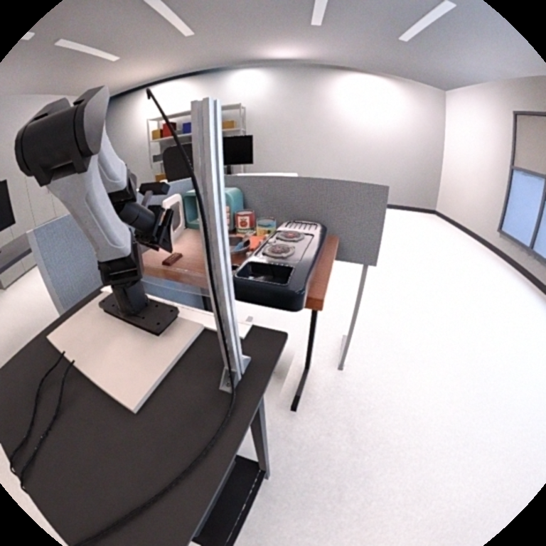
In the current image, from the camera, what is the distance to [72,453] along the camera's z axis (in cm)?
16.9

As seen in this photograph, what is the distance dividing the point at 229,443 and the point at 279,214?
75.5cm

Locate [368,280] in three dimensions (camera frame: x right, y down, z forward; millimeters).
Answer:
(821, 64, 1926)

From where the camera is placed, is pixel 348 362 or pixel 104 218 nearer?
pixel 104 218

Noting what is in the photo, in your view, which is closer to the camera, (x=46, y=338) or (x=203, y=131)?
(x=203, y=131)

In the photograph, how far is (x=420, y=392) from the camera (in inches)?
37.38

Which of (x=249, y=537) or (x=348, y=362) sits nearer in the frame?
(x=249, y=537)

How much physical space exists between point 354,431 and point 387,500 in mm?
360

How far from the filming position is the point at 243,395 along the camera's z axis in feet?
0.972

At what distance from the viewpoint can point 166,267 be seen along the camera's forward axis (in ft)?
1.947

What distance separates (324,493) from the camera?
0.594 meters

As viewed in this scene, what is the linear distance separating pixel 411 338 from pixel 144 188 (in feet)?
5.166

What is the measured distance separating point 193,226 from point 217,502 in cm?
98.3

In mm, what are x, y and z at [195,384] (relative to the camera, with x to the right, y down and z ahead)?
(-113, 163, 309)

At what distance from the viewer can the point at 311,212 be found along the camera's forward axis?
0.813 meters

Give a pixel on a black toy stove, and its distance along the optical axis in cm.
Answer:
[297,257], 56.7 cm

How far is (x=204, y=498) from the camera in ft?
0.545

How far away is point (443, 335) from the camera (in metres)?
1.283
